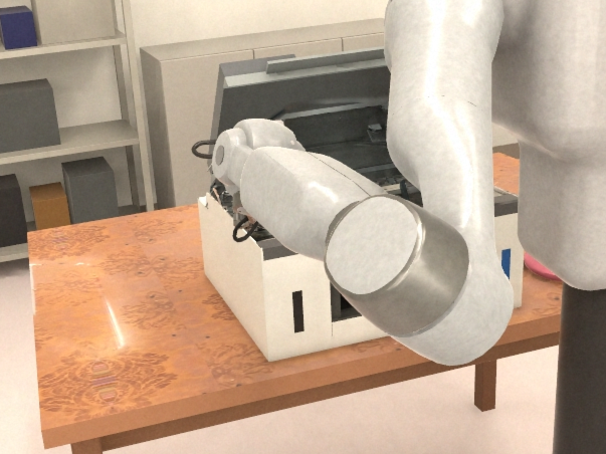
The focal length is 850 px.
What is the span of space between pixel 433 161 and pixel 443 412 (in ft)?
6.326

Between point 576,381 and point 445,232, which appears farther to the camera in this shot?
point 576,381

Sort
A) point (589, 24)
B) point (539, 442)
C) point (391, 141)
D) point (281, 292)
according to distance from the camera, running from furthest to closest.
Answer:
1. point (539, 442)
2. point (281, 292)
3. point (589, 24)
4. point (391, 141)

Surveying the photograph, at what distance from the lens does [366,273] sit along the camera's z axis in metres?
0.607

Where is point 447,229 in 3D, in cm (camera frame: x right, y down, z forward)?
(10.2, 0.2, 61.5)

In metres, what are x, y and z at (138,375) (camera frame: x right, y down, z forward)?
(-0.256, 0.230, 1.306)

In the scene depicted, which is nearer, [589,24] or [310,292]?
[589,24]

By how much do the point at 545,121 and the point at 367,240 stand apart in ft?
0.970

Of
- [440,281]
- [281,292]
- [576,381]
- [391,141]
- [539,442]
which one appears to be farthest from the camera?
[539,442]

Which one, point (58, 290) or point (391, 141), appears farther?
point (58, 290)

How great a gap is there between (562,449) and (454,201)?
53.6cm

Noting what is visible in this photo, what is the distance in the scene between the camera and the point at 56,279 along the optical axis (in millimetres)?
1666

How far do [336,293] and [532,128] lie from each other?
0.553 m

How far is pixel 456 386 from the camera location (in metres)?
2.630

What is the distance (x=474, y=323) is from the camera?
24.17 inches

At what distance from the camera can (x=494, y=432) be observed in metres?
2.402

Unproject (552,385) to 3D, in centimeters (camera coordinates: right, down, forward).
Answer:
(73.9, 47.2, 261.8)

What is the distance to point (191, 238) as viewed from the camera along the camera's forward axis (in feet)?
6.047

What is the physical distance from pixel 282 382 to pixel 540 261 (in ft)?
1.549

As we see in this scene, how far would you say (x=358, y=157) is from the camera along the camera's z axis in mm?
1578

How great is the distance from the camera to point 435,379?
2.672 meters

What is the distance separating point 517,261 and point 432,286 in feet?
2.904

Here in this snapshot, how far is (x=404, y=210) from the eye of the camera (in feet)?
2.021
